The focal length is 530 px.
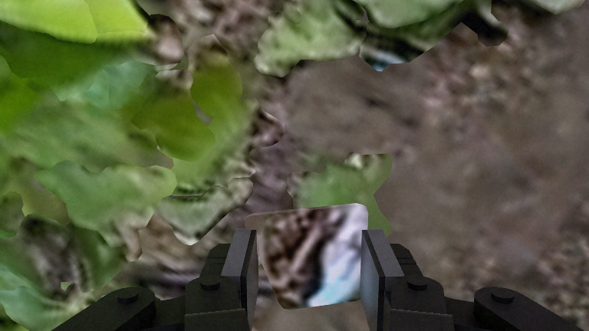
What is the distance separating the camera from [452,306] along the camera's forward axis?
0.127 metres

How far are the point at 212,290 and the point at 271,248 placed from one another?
44 mm

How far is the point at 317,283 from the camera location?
16.7 centimetres

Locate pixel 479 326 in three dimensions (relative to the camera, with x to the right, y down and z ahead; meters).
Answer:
(0.042, 0.036, 0.118)

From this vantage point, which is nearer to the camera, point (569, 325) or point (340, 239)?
point (569, 325)

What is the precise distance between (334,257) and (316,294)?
0.58 inches

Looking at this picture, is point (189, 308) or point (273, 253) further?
point (273, 253)

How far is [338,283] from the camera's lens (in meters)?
0.168

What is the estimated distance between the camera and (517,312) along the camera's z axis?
0.115 meters

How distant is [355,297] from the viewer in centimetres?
17.1

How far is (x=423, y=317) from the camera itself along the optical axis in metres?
0.103

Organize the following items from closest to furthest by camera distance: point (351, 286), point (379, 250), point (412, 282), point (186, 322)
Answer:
point (186, 322) < point (412, 282) < point (379, 250) < point (351, 286)

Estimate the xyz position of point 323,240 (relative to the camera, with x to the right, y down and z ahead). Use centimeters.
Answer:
(0.9, 2.3, 16.4)

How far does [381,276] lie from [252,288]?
0.039 m

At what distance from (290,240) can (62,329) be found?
74 millimetres

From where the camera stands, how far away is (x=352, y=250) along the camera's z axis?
0.166 meters

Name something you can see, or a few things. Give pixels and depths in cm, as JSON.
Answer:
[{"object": "small flat fragment", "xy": [317, 266], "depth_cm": 16.4}]

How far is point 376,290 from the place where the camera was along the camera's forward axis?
0.137 metres
